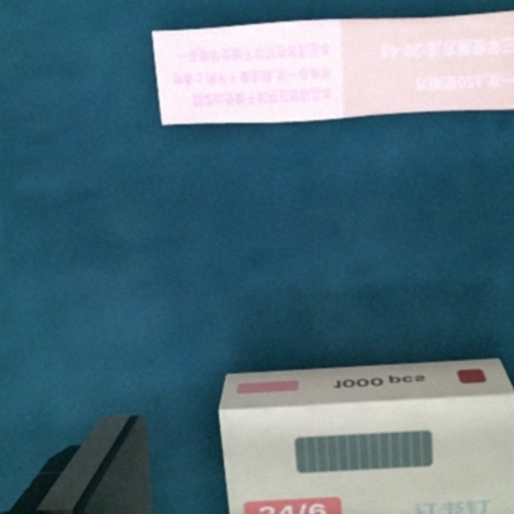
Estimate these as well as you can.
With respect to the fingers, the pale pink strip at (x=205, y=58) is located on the left.
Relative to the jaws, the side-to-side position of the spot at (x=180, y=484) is 3.5cm to the left.
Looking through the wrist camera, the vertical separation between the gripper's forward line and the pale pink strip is 7.0cm up.
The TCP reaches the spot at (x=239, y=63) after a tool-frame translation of 1.9cm to the left, 6.9cm up and 1.0cm forward.
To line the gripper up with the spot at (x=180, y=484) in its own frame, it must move 1.9cm down.
